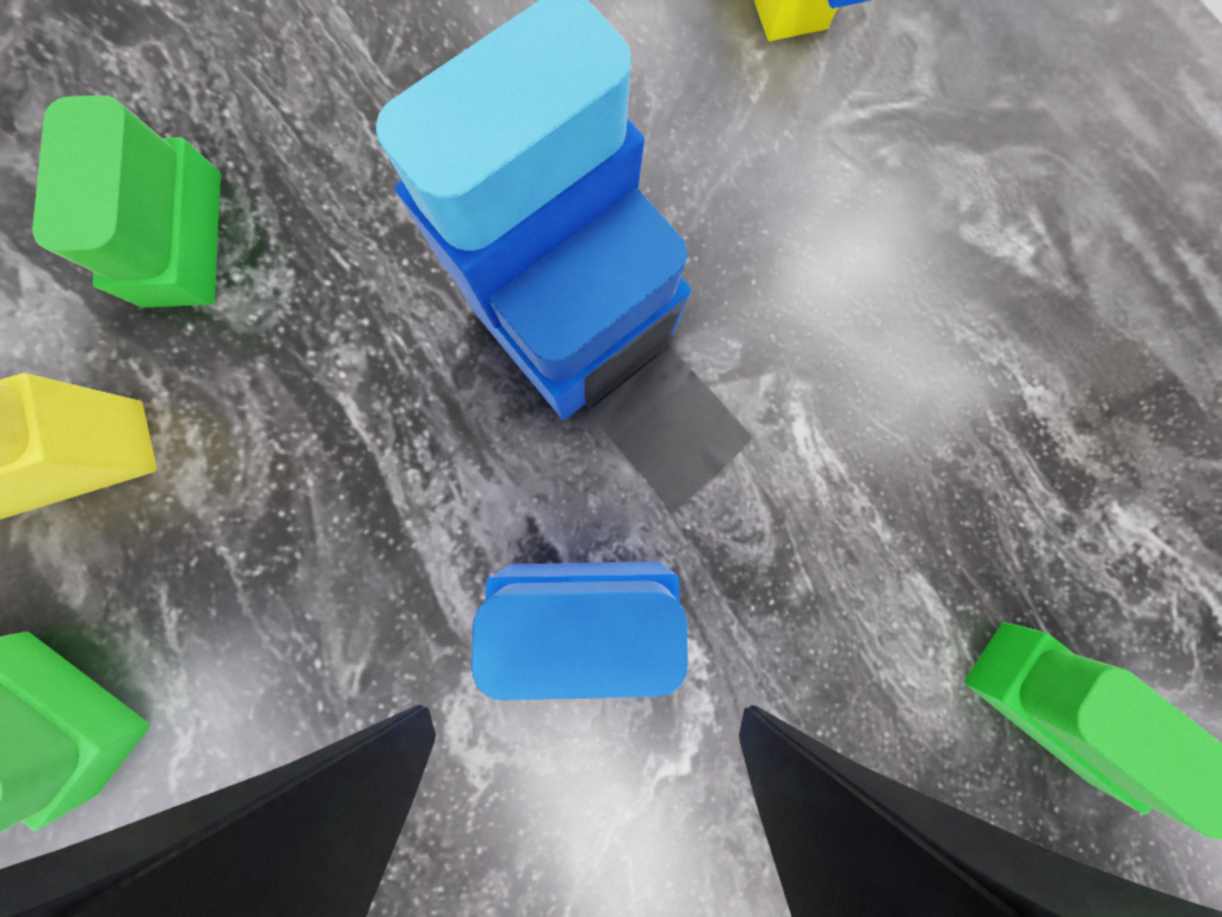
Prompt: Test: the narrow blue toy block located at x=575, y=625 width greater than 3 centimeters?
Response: Yep.

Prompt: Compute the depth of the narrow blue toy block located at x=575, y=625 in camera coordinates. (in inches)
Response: Looks like 4.8 inches.

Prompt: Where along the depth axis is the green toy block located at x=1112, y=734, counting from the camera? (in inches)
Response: About 5.6 inches.

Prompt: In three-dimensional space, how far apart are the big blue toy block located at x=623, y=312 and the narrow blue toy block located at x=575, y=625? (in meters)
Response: Straight line: 0.093 meters.

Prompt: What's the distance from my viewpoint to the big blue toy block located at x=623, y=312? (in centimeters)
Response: Close to 13.4 centimeters.

